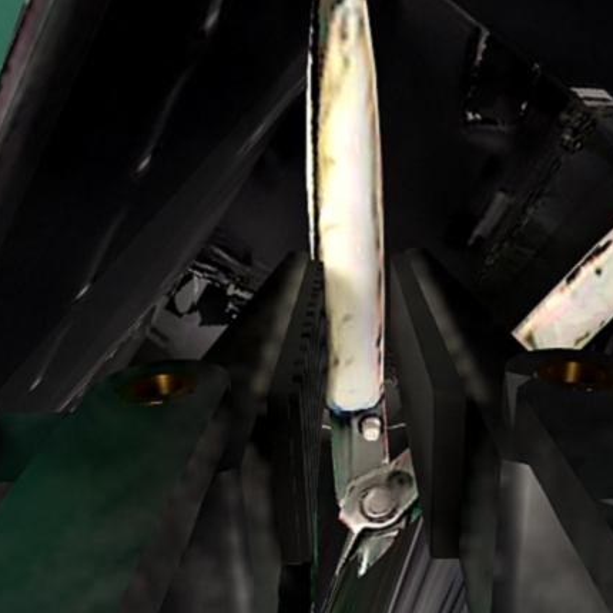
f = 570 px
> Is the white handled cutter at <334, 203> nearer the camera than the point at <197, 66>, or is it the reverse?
white handled cutter at <334, 203>
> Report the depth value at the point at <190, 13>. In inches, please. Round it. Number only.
4
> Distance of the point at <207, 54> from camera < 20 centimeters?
Yes
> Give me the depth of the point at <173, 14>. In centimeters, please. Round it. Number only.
11
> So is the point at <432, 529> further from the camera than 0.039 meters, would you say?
Yes
